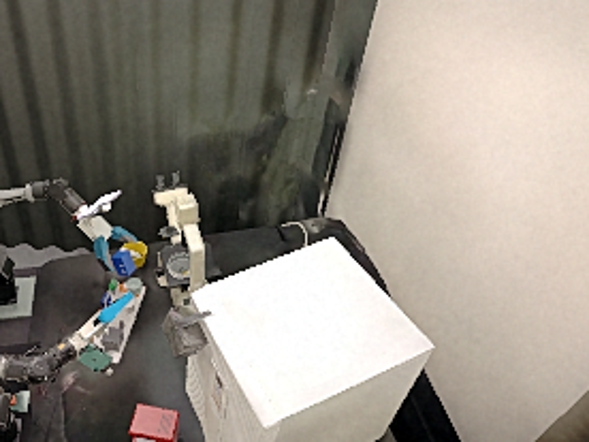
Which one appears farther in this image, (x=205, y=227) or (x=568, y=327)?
(x=205, y=227)

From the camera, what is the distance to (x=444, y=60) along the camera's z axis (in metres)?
1.66

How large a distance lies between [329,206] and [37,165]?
149.1cm

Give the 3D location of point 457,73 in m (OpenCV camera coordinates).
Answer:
(0.479, -0.448, 1.622)

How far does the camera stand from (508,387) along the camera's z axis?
1.69 meters

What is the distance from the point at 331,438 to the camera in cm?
126.5

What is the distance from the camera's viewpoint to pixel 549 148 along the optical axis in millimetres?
1393

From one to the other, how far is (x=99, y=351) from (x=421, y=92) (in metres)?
1.28

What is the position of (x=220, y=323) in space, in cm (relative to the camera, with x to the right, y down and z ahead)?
(-16.6, 22.0, 114.2)

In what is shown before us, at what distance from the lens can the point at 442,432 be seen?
1821 mm

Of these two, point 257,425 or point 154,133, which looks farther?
point 154,133

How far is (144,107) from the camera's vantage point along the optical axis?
2307 mm

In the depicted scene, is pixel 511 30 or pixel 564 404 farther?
pixel 564 404

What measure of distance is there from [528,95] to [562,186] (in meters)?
0.25

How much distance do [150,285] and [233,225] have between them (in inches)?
37.22

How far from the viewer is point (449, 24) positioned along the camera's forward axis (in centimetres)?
161.3

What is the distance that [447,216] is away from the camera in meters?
1.79
